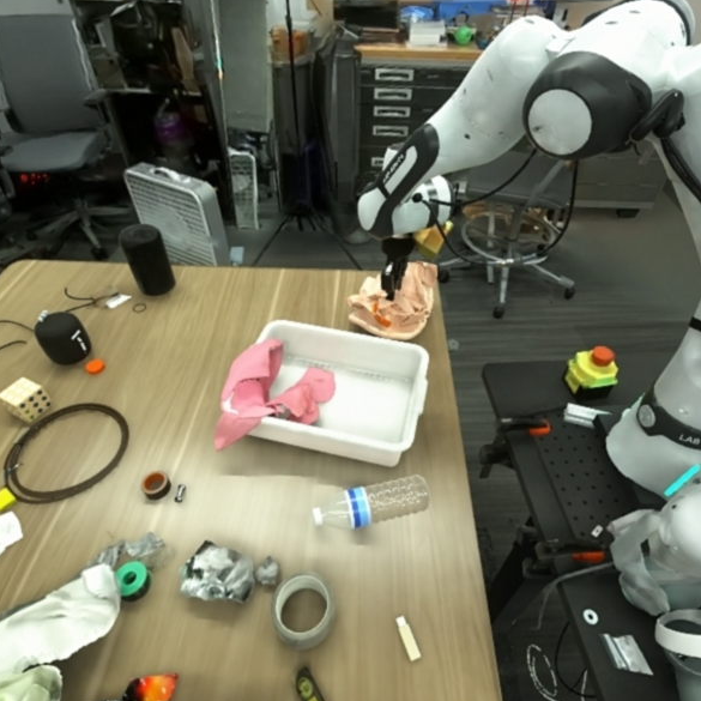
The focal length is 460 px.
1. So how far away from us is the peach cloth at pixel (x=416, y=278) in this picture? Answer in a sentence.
The range from the camera to the peach cloth at pixel (x=416, y=278) is 110.6cm.
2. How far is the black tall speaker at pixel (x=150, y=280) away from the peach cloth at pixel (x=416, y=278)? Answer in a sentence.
The actual distance between the black tall speaker at pixel (x=150, y=280) and the peach cloth at pixel (x=416, y=278) is close to 67.7cm.
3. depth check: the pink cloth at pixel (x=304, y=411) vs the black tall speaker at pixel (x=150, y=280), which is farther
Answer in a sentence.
When the pink cloth at pixel (x=304, y=411) and the black tall speaker at pixel (x=150, y=280) are compared by camera distance, the farther is the black tall speaker.
